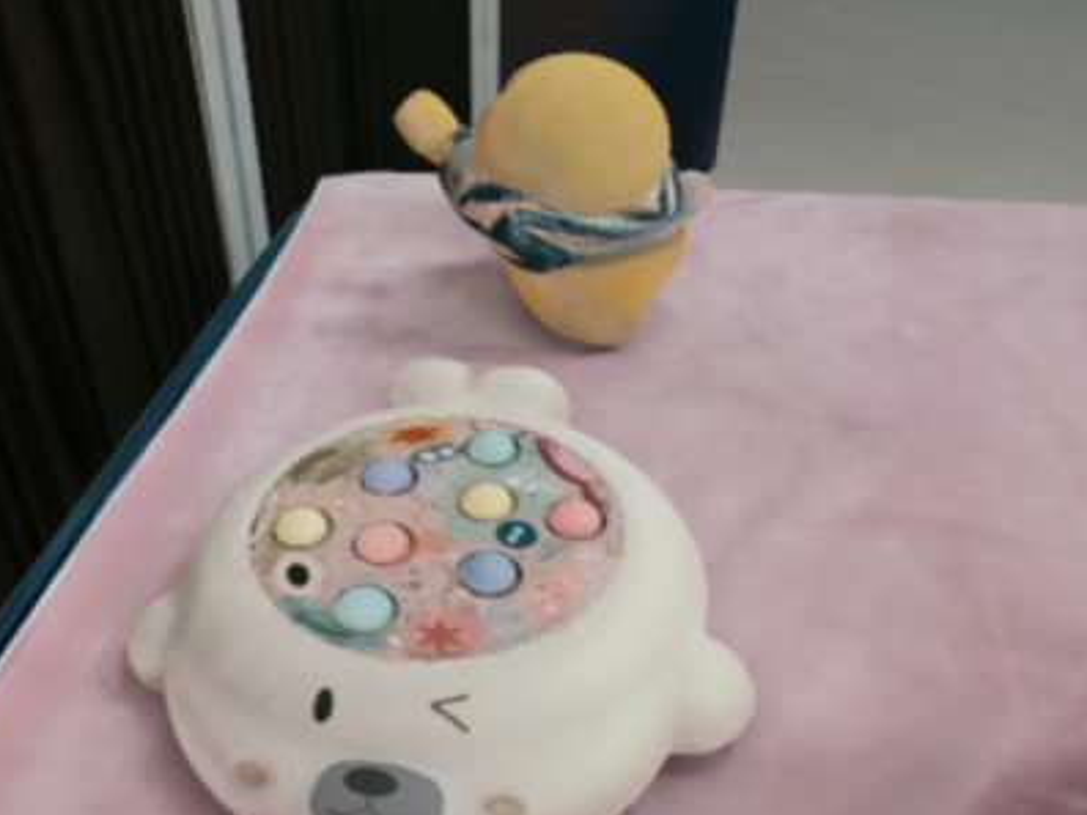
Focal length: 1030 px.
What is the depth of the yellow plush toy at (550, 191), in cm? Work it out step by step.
Real size ≈ 11.7 cm
Endpoints: (486, 241), (660, 107)
Size in the image = √((660 - 486)² + (241 - 107)²) = 220 px
Depth = focal length × real size / size in the image = 1030 × 11.7 / 220 = 54.8 cm
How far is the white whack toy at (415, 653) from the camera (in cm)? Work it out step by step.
Real size ≈ 20.3 cm
Endpoints: (211, 790), (660, 491)
Size in the image = √((660 - 211)² + (790 - 491)²) = 539 px
Depth = focal length × real size / size in the image = 1030 × 20.3 / 539 = 38.8 cm
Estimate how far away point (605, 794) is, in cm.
33.4
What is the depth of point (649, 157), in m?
0.554
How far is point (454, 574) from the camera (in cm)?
37.8
